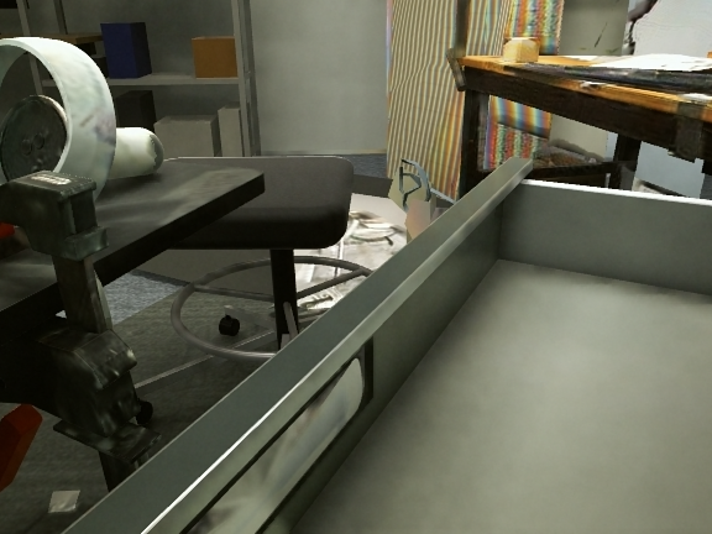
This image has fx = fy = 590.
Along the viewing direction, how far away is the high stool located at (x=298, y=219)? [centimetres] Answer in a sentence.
It's 102.0 centimetres away.
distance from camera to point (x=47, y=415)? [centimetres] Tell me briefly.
135.2 centimetres or so.
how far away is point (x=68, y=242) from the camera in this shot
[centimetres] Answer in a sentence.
It's about 23.3 centimetres away.
